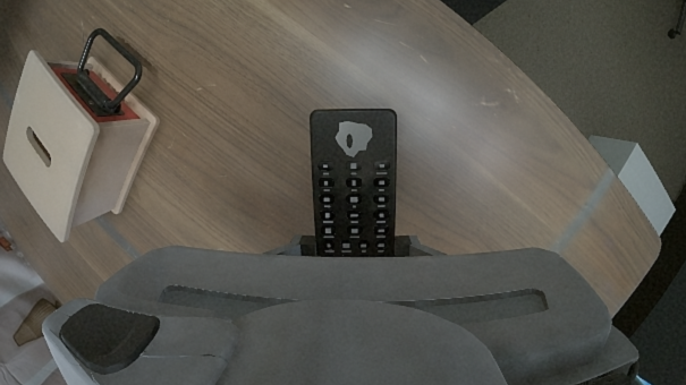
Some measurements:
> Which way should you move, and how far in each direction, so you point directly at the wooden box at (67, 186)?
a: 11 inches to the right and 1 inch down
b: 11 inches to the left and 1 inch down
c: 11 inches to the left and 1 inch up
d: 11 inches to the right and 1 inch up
c
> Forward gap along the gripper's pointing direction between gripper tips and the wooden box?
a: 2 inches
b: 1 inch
b
